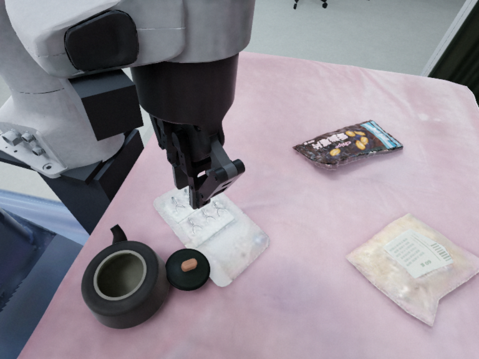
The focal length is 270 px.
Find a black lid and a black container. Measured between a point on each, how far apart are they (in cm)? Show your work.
Black lid: pixel (187, 267), depth ≈ 34.1 cm
Black container: pixel (120, 291), depth ≈ 34.5 cm
Difference in the image plane ≈ 9.3 cm
Depth difference = 34.5 − 34.1 = 0.4 cm
Straight-line distance = √(difference in the image plane² + depth difference²) = √(9.3² + 0.4²) = 9.3 cm
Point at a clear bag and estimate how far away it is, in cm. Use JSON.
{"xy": [421, 277], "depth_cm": 36.4}
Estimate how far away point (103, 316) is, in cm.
28.9
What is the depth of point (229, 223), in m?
0.418
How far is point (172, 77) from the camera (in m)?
0.159
